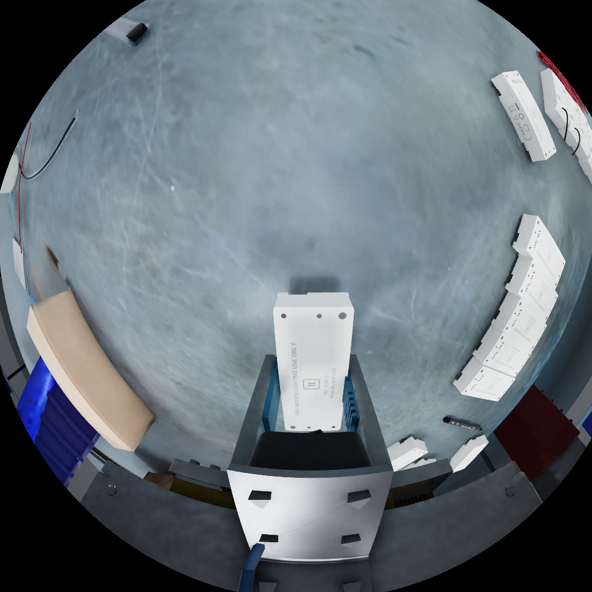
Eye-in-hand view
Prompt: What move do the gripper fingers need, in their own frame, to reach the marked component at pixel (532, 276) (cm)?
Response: right: 21.3; up: 5.3; forward: 2.5

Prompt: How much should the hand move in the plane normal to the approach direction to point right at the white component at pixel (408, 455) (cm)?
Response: right: 12.6; down: 18.8

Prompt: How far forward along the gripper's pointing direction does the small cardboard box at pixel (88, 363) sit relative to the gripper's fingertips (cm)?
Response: 1.4

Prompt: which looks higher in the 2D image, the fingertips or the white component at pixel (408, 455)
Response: the fingertips

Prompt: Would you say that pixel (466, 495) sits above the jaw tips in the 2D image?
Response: no

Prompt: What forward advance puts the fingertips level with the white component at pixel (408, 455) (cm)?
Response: 2.1

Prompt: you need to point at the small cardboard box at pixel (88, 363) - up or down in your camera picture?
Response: down

